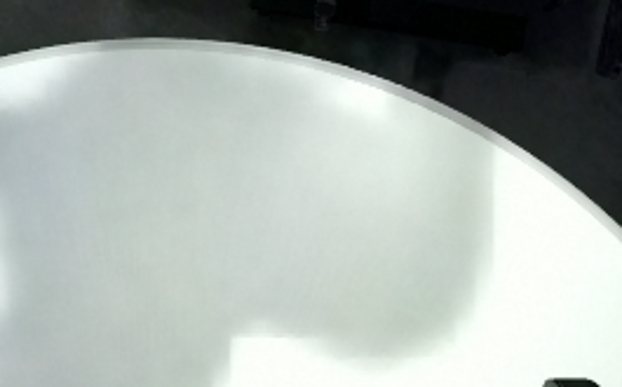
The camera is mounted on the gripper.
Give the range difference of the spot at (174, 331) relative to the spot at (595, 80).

-107.2cm

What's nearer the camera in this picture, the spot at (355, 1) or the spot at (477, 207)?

the spot at (477, 207)

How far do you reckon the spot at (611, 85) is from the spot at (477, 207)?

122.8cm

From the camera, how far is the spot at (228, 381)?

46.5cm

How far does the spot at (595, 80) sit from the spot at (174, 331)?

133.2cm

